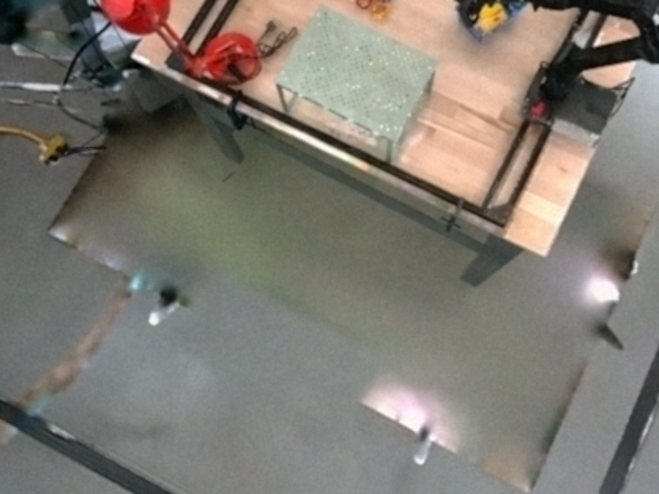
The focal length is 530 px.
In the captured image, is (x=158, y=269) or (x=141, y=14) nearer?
(x=141, y=14)

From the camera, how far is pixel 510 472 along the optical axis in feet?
6.395

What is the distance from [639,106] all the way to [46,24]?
103.64 inches

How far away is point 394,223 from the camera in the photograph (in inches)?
86.61

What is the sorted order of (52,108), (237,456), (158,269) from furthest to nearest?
(52,108) > (158,269) > (237,456)

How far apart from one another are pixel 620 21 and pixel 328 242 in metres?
1.242

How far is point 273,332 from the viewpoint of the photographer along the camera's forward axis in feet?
7.006

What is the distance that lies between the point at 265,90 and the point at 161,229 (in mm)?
1032

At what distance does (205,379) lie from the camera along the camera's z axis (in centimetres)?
211.3

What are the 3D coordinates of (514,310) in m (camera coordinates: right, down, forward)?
(0.739, 0.253, 2.084)

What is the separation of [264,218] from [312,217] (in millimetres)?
204

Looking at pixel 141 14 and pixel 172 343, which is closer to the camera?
pixel 141 14

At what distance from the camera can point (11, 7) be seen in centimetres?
255.8

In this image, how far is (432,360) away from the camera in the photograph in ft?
6.771

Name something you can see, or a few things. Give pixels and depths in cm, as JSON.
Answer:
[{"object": "red desk lamp", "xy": [230, 52], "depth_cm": 137.4}, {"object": "light green mesh shelf", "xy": [390, 134], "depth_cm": 123.6}]

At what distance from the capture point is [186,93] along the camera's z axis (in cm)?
177.9

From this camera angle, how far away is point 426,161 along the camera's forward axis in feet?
4.510

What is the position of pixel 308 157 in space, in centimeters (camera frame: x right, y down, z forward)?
(-6.6, -28.2, 170.9)
